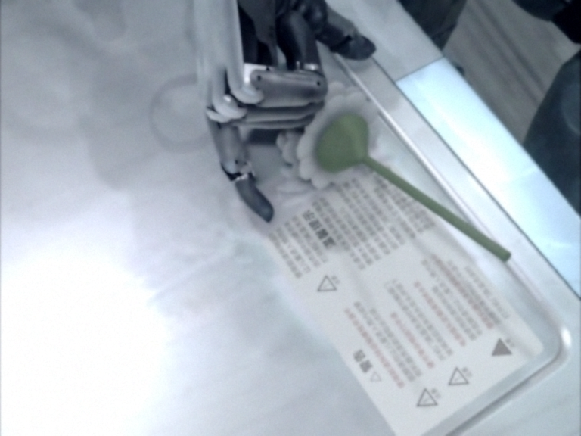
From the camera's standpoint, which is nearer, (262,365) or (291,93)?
(291,93)

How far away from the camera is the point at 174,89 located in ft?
1.520

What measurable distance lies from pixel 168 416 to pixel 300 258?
10.4 centimetres

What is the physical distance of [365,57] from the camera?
43.2 cm

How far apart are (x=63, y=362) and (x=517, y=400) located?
22.2 centimetres

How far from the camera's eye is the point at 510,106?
58.04 inches

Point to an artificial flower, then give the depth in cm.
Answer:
[313, 153], 40.8 cm

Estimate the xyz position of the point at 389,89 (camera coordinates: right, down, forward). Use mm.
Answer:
(57, -74, 462)

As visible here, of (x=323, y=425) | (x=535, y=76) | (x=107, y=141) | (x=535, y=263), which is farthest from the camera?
(x=535, y=76)

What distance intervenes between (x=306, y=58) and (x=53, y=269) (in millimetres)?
173

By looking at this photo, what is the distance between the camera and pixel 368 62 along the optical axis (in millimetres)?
470

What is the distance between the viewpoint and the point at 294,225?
42.6cm

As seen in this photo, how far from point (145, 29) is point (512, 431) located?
0.308m

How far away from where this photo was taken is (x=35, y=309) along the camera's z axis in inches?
15.83

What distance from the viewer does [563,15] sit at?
65.2 centimetres

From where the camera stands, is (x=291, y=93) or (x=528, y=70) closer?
(x=291, y=93)

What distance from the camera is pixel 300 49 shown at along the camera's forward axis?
34.9 centimetres

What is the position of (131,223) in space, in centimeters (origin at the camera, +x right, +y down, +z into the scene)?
(-8.5, 0.3, 42.4)
